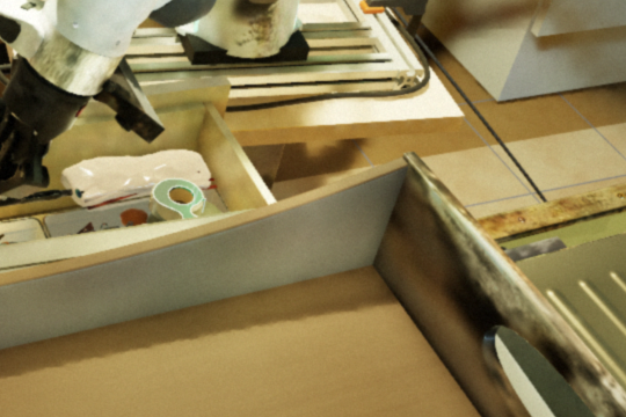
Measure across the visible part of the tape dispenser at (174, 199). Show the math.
True size ≈ 6.7 cm
Opposite edges: (149, 199), (206, 199)
Size in the image = 206 - 149 = 57 px
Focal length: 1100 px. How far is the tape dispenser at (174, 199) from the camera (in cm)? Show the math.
Distance from the camera = focal length · true size / size in the image = 1100 · 6.7 / 57 = 129.3 cm
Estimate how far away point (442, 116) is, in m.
1.584
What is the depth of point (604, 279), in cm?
75.7
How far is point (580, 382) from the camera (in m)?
0.529
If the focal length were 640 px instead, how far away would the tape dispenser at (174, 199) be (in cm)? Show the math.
Distance from the camera = focal length · true size / size in the image = 640 · 6.7 / 57 = 75.2 cm
